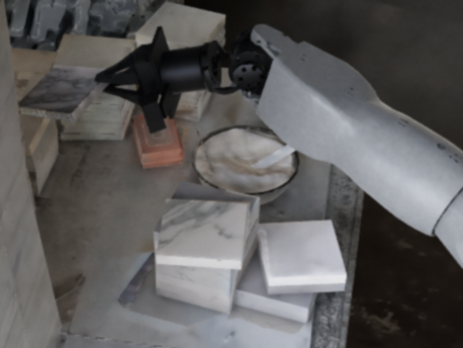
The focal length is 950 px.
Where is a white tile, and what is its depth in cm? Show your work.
Pixel: (315, 248)
Endpoints: (261, 255), (340, 251)
Size in pixels = sqrt((340 - 261)^2 + (255 - 251)^2) = 79 px
Real size: about 10.0 cm
Distance from the camera = focal length * real size / size in pixels = 950 * 10.0 / 79 = 120.3 cm
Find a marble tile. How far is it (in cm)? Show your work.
Pixel: (196, 225)
Endpoints: (160, 229), (246, 235)
Size in pixels = sqrt((246 - 160)^2 + (235 - 229)^2) = 86 px
Real size: about 10.2 cm
Distance from the camera = focal length * real size / size in pixels = 950 * 10.2 / 86 = 112.7 cm
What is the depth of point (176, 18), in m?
1.430
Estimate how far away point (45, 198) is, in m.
1.374
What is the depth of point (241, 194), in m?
1.197
